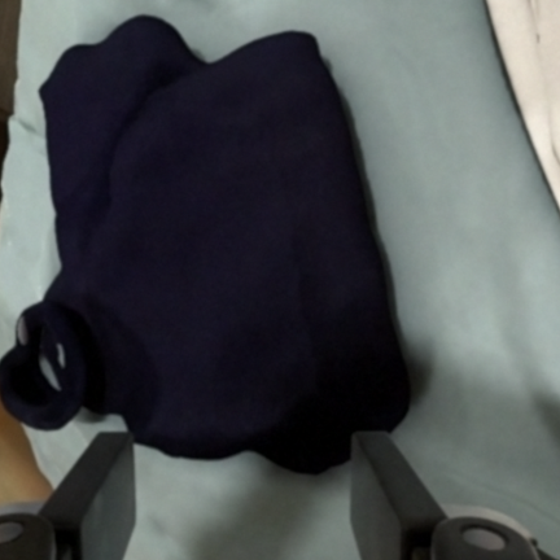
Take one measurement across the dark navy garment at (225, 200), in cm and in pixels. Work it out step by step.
Actual span ≈ 18.6 cm
Edges: (193, 460), (246, 43)
Span in the image = √((246 − 193)² + (460 − 43)²) = 420 px
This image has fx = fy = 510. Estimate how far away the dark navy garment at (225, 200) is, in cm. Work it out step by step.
Distance from the camera = focal length × actual span / span in the image = 510 × 18.6 / 420 = 22.6 cm
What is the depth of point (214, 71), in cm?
22.0
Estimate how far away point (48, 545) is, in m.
0.062
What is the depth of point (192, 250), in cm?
24.0
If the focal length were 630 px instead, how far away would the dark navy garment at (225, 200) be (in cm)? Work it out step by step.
Distance from the camera = focal length × actual span / span in the image = 630 × 18.6 / 420 = 27.9 cm
